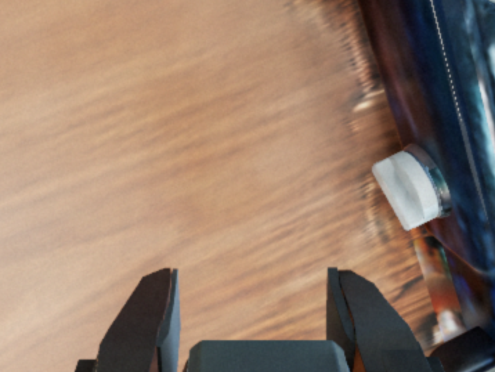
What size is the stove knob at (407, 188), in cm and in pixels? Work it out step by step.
True span ≈ 2.7 cm
Edges: (389, 156), (426, 220)
Apparent span = sqrt((426 - 389)^2 + (220 - 156)^2) = 74 px
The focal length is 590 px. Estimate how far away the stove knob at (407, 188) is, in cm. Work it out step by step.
Depth = focal length * true span / apparent span = 590 * 2.7 / 74 = 21.5 cm
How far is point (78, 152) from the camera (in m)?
0.208
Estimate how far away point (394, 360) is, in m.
0.135
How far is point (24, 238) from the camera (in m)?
0.214
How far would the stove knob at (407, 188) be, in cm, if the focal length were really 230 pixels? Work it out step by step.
Depth = focal length * true span / apparent span = 230 * 2.7 / 74 = 8.4 cm
